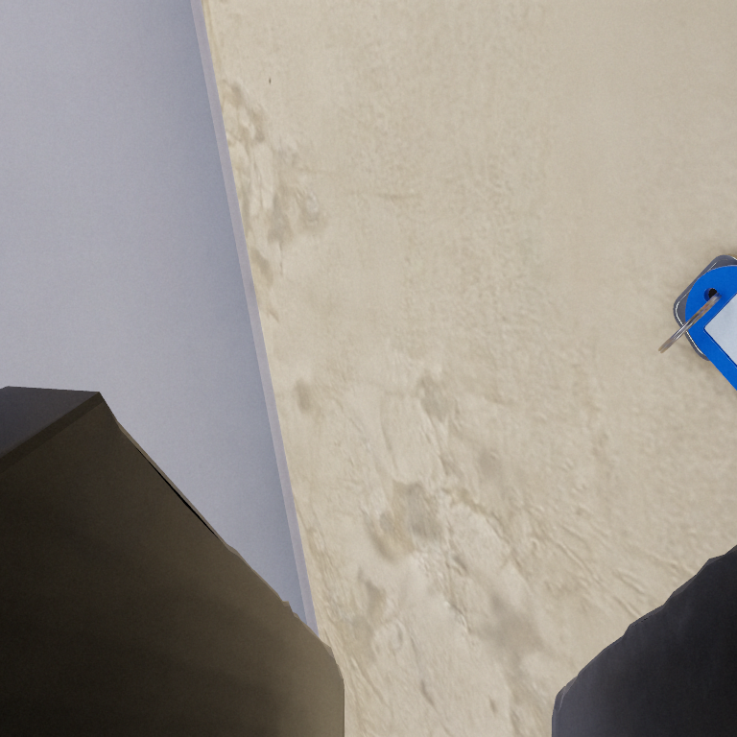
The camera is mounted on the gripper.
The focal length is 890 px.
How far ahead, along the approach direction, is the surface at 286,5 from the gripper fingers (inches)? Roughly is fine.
11 in
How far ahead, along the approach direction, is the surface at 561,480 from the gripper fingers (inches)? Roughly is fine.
7 in
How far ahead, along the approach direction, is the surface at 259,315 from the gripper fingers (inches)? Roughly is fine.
12 in
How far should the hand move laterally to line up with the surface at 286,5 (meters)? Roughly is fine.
left: 0.05 m
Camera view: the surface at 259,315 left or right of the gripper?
left
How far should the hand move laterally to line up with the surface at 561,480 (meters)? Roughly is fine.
right: 0.04 m
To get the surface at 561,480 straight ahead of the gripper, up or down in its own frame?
down
